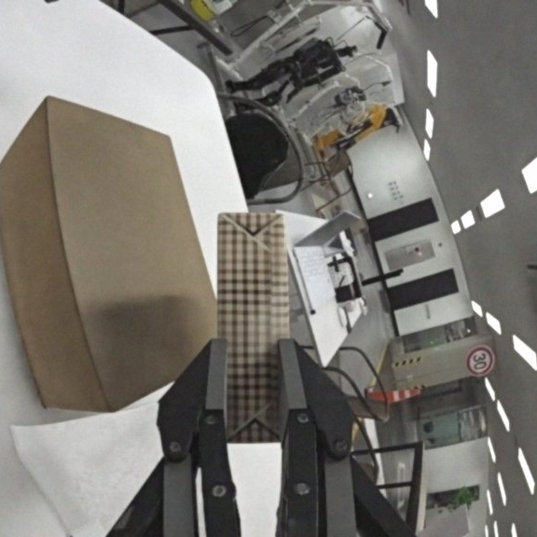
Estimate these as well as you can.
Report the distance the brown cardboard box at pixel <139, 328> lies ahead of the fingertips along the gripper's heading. 6.4 centimeters forward.
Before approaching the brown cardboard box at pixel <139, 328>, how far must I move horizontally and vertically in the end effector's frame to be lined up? Move the gripper 7.1 centimeters to the left and 3.3 centimeters down.
